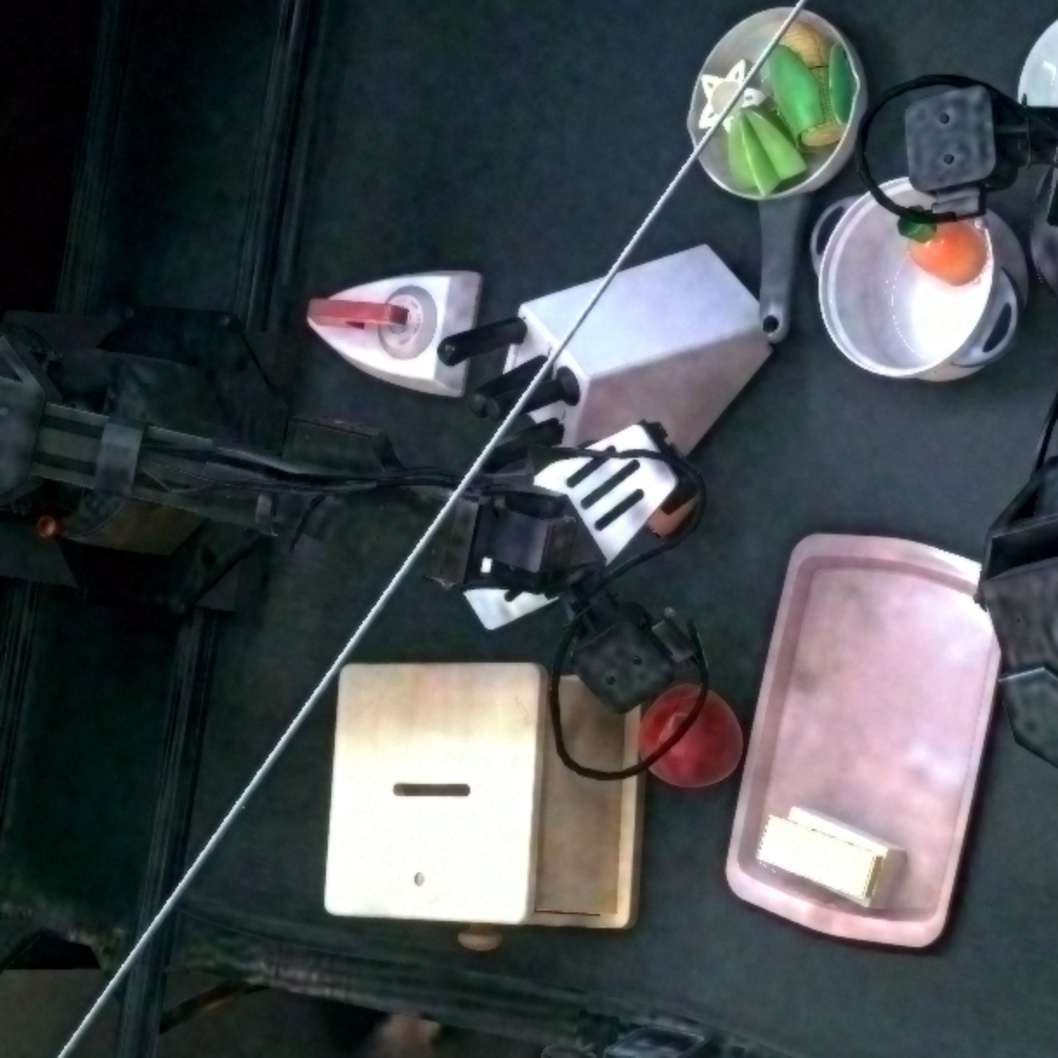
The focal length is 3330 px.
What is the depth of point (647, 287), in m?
1.96
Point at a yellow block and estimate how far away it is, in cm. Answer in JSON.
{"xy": [835, 862], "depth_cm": 186.6}
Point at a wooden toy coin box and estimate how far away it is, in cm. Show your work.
Location: (496, 842)
Endpoints: (331, 796), (643, 814)
Size in pixels = √((643 − 331)² + (814 − 796)²) = 313 px
True size ≈ 18.6 cm
Distance from the camera = focal length × true size / size in pixels = 3330 × 18.6 / 313 = 197.9 cm
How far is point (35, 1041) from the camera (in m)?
3.29
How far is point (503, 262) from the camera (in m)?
2.11
